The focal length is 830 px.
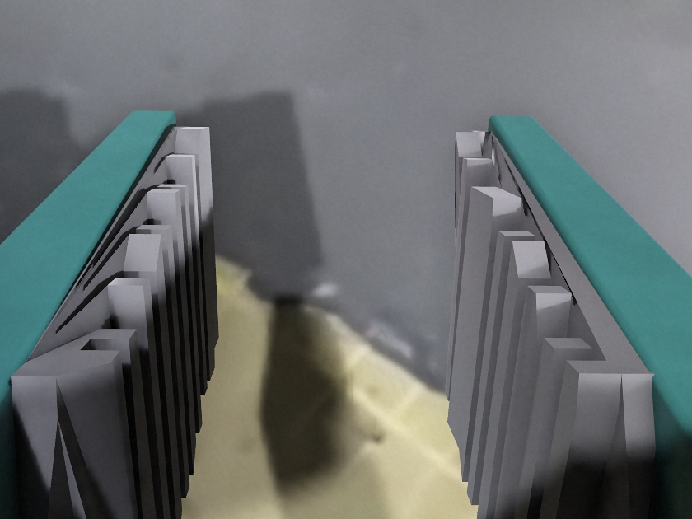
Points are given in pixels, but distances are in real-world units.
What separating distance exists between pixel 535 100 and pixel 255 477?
0.223ft

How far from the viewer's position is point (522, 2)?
0.114m

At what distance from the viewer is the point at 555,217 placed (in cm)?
5.6

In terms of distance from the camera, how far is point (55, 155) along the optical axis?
0.378ft

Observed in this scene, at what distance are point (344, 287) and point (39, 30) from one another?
55 millimetres

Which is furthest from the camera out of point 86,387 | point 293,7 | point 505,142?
point 293,7

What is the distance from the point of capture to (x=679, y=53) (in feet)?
0.378

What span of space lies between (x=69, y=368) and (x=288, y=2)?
8.5 centimetres

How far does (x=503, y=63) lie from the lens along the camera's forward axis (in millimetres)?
115

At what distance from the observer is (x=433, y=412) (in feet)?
0.398

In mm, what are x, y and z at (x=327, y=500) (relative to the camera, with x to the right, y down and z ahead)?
(-3, 36, 123)

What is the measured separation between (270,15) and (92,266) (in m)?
0.074

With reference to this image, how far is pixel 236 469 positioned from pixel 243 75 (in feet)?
0.188

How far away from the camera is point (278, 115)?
115mm

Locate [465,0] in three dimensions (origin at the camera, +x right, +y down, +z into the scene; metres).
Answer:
(0.016, -0.036, 0.114)

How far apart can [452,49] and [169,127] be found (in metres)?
0.053

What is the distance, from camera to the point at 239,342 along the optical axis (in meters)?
0.119

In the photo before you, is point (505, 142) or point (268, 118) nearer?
point (505, 142)

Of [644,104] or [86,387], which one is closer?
[86,387]

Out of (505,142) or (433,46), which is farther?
(433,46)

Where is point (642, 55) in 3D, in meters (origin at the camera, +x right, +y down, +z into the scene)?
(0.041, -0.028, 0.115)

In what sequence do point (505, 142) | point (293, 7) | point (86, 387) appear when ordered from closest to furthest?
point (86, 387)
point (505, 142)
point (293, 7)

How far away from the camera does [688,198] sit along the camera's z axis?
0.118 meters
